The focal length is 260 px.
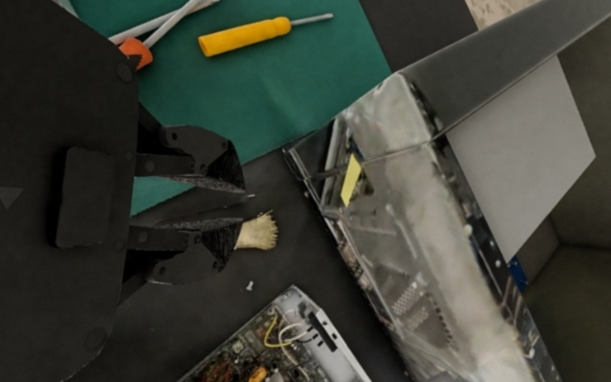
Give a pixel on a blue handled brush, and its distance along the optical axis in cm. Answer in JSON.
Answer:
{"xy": [262, 238], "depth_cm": 29.0}

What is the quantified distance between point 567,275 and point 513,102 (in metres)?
0.446

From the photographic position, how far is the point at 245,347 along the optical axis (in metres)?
0.280

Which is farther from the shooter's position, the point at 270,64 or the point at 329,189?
the point at 270,64

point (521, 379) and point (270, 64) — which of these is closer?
point (521, 379)

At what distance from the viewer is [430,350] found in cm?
25.6

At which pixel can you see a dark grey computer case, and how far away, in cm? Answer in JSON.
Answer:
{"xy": [575, 147], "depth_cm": 18.2}

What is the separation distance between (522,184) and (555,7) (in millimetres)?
123

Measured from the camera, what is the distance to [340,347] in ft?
0.757

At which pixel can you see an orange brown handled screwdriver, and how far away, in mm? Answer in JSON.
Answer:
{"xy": [164, 18], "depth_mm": 269}

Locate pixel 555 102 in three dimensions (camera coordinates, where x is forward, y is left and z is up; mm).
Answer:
(177, -186, 66)

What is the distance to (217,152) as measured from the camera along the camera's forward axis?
14.8cm

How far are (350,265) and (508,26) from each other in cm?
27.0

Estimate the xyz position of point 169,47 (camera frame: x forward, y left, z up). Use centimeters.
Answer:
(27.8, 13.4, 14.5)

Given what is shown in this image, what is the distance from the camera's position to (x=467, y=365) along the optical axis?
20.5 centimetres

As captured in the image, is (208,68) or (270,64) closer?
(208,68)

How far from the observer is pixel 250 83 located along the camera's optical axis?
30.2 centimetres

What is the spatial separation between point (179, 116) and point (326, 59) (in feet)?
0.615

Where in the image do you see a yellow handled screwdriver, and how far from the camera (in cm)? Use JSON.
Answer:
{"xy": [269, 26], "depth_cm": 29.3}

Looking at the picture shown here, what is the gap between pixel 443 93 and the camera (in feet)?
0.401

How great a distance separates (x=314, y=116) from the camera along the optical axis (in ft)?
1.062
